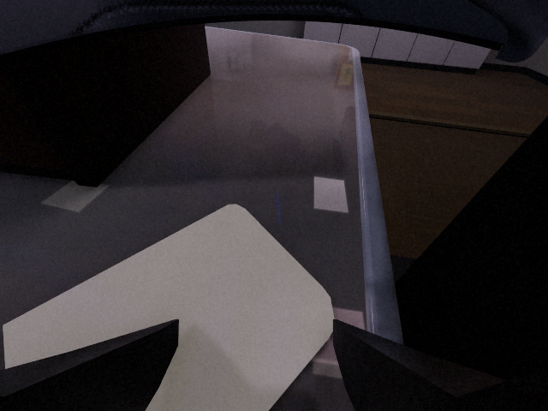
From the end effector fingertips to the point at (58, 65) it is 16cm.
To be level with the point at (213, 276), the gripper must still advance 2cm.
The distance separating the point at (89, 80) from the fingertips is 17cm.
